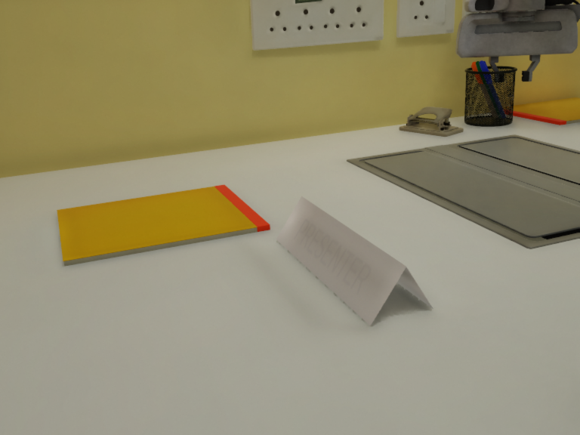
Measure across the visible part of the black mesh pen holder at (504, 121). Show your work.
Physical span ≈ 8.9 cm
Edge pixels: (465, 96), (514, 96)
Apparent span = 514 - 465 = 49 px
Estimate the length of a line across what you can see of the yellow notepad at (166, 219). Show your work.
Physical span ≈ 21.0 cm
Edge pixels: (60, 238), (249, 206)
Apparent span = sqrt((249 - 60)^2 + (238 - 206)^2) = 192 px
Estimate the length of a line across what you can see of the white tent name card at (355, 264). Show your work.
Physical span ≈ 5.4 cm
Edge pixels: (332, 290), (374, 244)
Apparent span = sqrt((374 - 332)^2 + (290 - 244)^2) = 62 px
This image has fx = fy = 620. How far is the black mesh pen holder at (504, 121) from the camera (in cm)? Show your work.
Distance = focal length * physical span / apparent span = 620 * 8.9 / 49 = 112.6 cm
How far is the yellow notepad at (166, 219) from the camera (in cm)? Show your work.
Distance = focal length * physical span / apparent span = 620 * 21.0 / 192 = 67.8 cm
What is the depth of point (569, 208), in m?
0.675
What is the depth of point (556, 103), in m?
1.260
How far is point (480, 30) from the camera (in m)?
1.084
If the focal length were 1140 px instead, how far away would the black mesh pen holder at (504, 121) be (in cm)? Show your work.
Distance = focal length * physical span / apparent span = 1140 * 8.9 / 49 = 207.1 cm
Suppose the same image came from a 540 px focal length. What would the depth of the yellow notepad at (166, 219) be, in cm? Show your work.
Distance = focal length * physical span / apparent span = 540 * 21.0 / 192 = 59.1 cm
